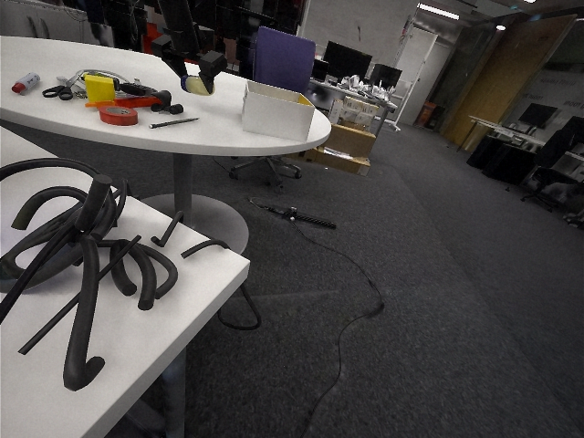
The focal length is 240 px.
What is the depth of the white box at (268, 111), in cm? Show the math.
Physical span: about 18.6 cm
Endpoints: (242, 105), (311, 121)
Span in the image = sqrt((311 - 242)^2 + (121 - 105)^2) = 71 px
Depth = focal length * physical span / span in the image = 240 * 18.6 / 71 = 62.9 cm
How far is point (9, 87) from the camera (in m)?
0.511
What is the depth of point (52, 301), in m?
0.163
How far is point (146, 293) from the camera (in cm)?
15.9
